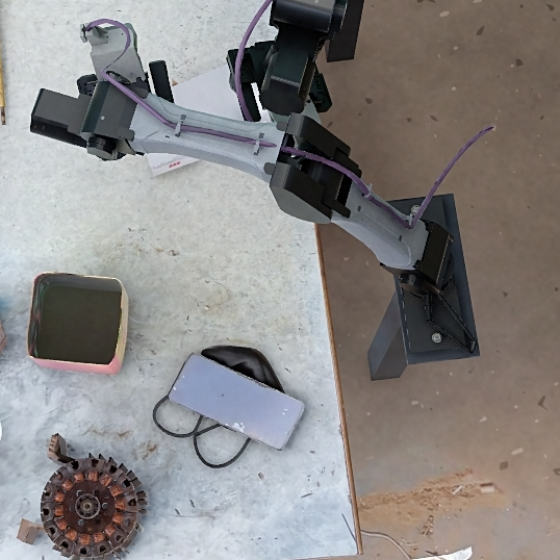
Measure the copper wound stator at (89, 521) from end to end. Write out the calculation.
Real size ≈ 12.2 cm
Edge pixels: (89, 458), (89, 557)
Size in the image = 557 - 458 = 99 px
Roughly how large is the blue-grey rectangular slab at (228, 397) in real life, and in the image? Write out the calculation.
Real size ≈ 16.9 cm
Edge pixels: (178, 374), (294, 428)
Size in the image = sqrt((294 - 178)^2 + (428 - 374)^2) = 128 px
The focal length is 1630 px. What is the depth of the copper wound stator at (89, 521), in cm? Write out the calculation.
Distance = focal length * real size / size in the image = 1630 * 12.2 / 99 = 200.9 cm
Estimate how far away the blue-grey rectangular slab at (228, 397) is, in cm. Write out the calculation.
Distance = focal length * real size / size in the image = 1630 * 16.9 / 128 = 215.2 cm
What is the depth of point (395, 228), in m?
2.003
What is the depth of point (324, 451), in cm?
214.9
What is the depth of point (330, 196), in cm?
188.7
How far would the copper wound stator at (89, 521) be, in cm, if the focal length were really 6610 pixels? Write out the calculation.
Distance = focal length * real size / size in the image = 6610 * 12.2 / 99 = 814.6 cm
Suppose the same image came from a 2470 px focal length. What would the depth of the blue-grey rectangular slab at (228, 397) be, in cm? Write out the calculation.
Distance = focal length * real size / size in the image = 2470 * 16.9 / 128 = 326.1 cm
